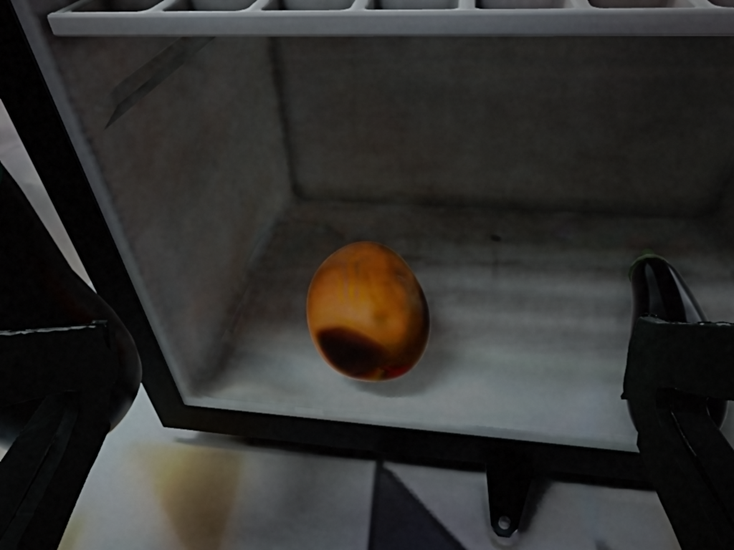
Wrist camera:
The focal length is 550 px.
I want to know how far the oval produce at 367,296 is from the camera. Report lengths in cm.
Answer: 29.9 centimetres
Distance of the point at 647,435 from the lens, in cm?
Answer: 8.7 centimetres
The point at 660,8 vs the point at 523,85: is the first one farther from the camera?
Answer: no
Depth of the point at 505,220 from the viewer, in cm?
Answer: 44.9 centimetres
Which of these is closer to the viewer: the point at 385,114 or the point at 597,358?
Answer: the point at 597,358
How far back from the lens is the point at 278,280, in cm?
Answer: 40.6 centimetres
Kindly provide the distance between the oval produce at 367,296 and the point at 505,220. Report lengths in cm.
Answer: 19.6 centimetres
